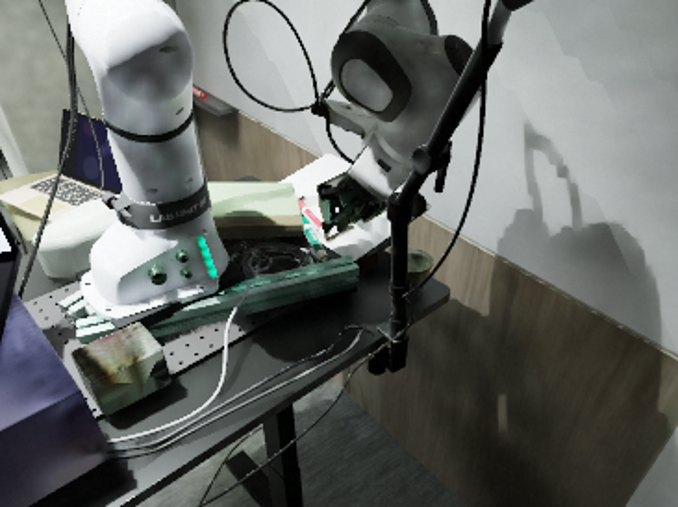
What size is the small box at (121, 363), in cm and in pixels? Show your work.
Real size: about 9.4 cm
Endpoints: (107, 335), (139, 399)
Size in pixels = sqrt((139 - 107)^2 + (399 - 335)^2) = 72 px
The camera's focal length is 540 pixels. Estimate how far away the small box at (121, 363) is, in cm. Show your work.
Depth = focal length * real size / size in pixels = 540 * 9.4 / 72 = 70.5 cm
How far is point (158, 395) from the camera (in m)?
0.724
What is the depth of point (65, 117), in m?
1.681
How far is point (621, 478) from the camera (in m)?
1.114
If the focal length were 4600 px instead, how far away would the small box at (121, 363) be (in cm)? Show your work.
Depth = focal length * real size / size in pixels = 4600 * 9.4 / 72 = 600.6 cm
